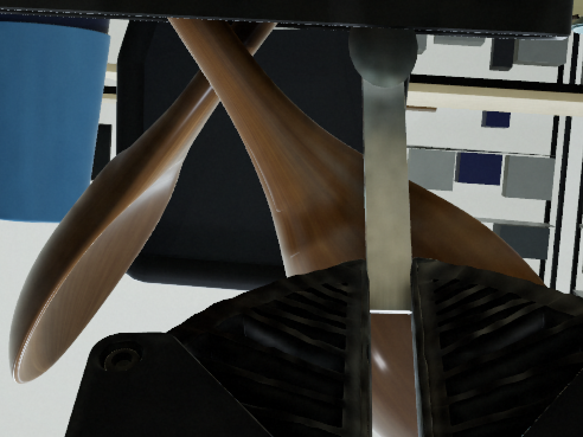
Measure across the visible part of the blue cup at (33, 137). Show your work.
Physical size: about 10.3 cm
Opposite edges: (28, 222), (41, 23)
Size in pixels = sqrt((41 - 28)^2 + (222 - 23)^2) = 199 px
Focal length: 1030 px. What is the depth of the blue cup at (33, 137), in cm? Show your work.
Depth = focal length * physical size / size in pixels = 1030 * 10.3 / 199 = 53.3 cm
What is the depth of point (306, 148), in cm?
23.2
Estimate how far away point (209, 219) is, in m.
1.059
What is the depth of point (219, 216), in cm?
105.8
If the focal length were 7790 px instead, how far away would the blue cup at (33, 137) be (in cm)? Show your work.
Depth = focal length * physical size / size in pixels = 7790 * 10.3 / 199 = 403.2 cm
